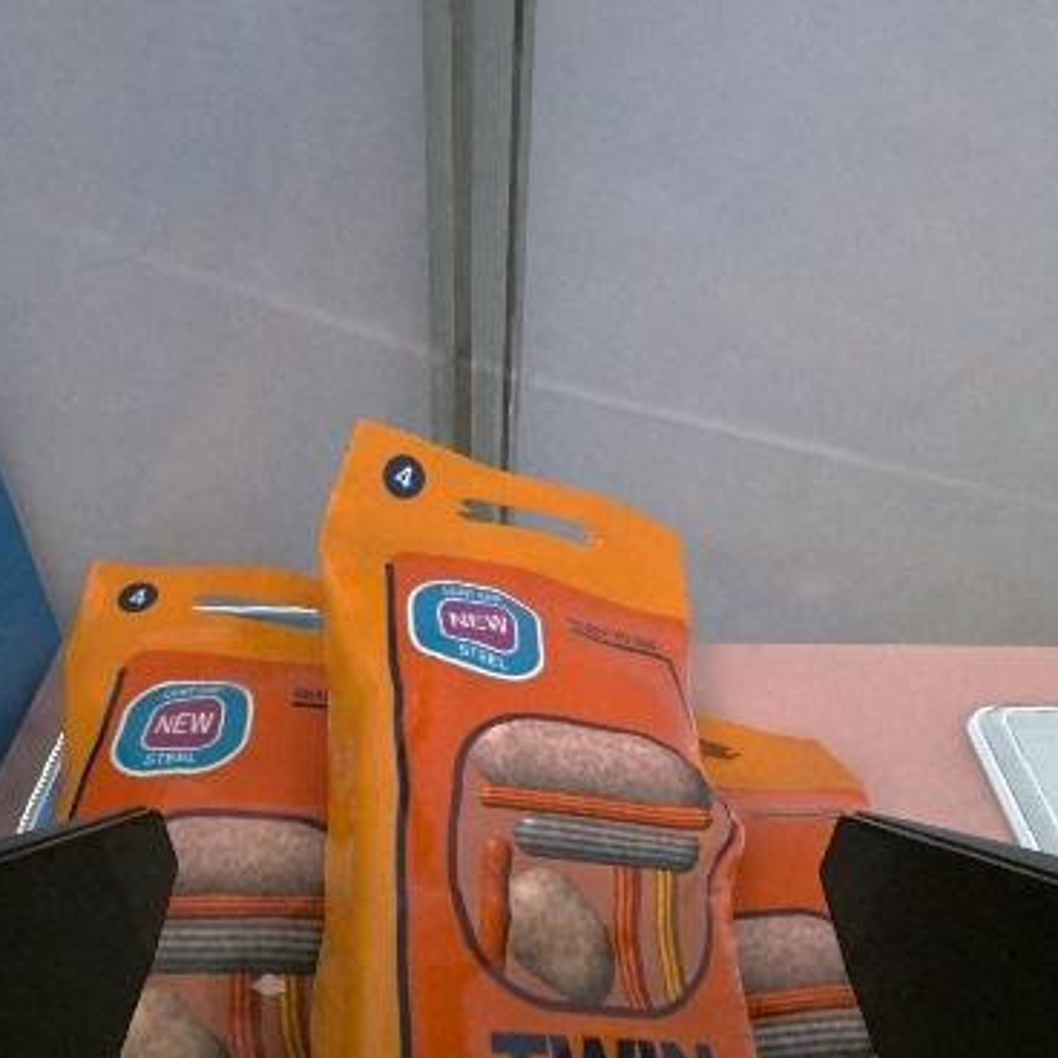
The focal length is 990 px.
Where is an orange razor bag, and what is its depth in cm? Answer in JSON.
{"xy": [533, 812], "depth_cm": 14.1}
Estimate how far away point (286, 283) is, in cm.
30.2
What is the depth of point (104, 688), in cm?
18.0
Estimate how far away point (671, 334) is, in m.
0.371
